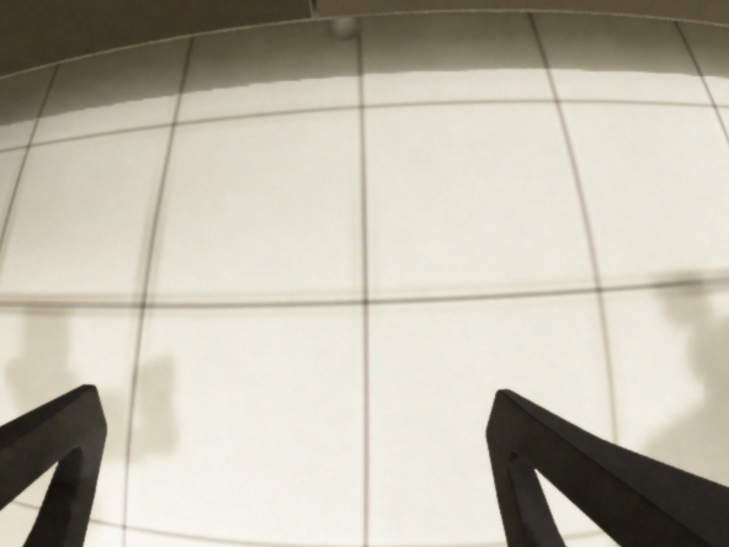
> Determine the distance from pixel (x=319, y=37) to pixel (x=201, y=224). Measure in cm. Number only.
25.5
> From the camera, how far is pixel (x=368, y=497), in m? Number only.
0.379
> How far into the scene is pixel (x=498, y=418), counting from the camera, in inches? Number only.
4.4
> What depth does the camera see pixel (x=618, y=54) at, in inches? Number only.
20.1
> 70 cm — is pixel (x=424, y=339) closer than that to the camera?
yes
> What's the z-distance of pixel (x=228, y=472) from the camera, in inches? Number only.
15.4
